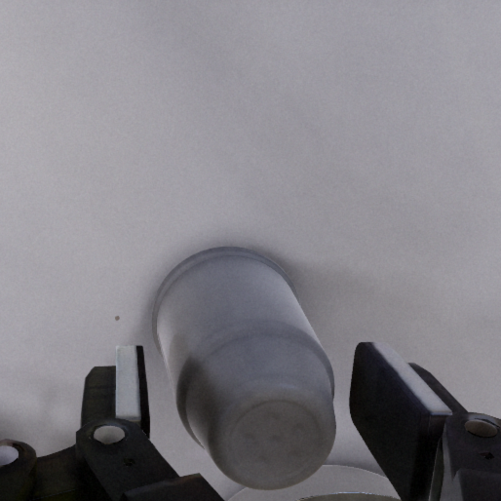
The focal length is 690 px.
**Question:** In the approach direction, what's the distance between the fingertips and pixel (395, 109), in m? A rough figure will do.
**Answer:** 0.04 m more.

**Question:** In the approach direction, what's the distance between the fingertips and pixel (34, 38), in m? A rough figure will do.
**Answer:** 0.04 m more.

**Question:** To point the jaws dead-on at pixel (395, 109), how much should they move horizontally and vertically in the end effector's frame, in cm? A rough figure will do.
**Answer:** The gripper should go 5 cm to the right and 6 cm up.

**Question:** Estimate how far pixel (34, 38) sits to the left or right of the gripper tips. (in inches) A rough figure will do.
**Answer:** Best guess: 2 in to the left.

